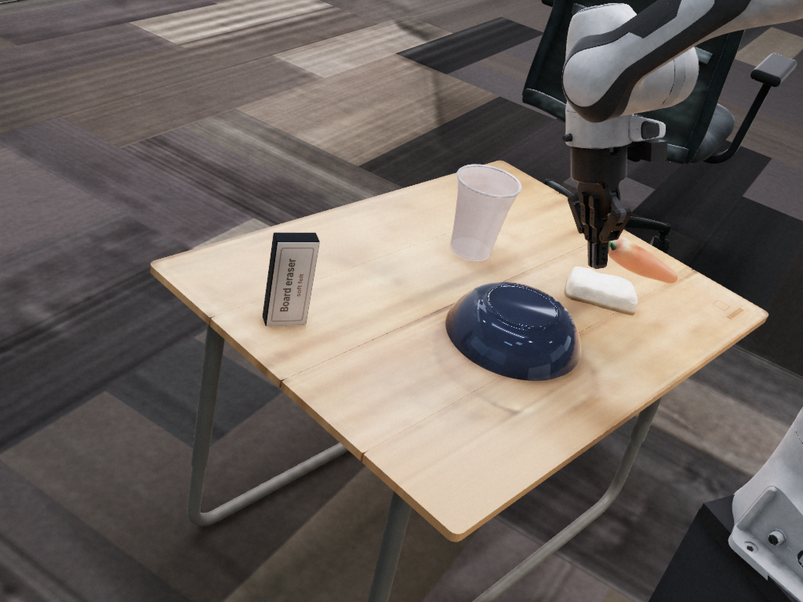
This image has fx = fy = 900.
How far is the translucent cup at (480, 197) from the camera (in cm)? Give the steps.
Real span ≈ 15.2 cm
Opposite edges: (454, 253), (495, 167)
Span in the image = √((495 − 454)² + (253 − 167)²) = 95 px
Distance = focal length × real span ÷ span in the image = 900 × 15.2 ÷ 95 = 144.0 cm
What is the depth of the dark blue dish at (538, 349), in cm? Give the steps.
Real span ≈ 19.3 cm
Opposite edges: (450, 309), (581, 352)
Span in the image = √((581 − 450)² + (352 − 309)²) = 138 px
Distance = focal length × real span ÷ span in the image = 900 × 19.3 ÷ 138 = 125.9 cm
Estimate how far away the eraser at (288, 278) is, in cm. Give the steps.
Real span ≈ 6.0 cm
Opposite edges: (267, 276), (312, 282)
Span in the image = √((312 − 267)² + (282 − 276)²) = 45 px
Distance = focal length × real span ÷ span in the image = 900 × 6.0 ÷ 45 = 120.0 cm
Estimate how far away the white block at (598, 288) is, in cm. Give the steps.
Real span ≈ 11.5 cm
Opposite edges: (566, 280), (637, 299)
Span in the image = √((637 − 566)² + (299 − 280)²) = 73 px
Distance = focal length × real span ÷ span in the image = 900 × 11.5 ÷ 73 = 141.8 cm
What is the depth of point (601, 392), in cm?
123.2
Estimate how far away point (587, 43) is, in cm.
104.5
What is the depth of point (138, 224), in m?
2.30
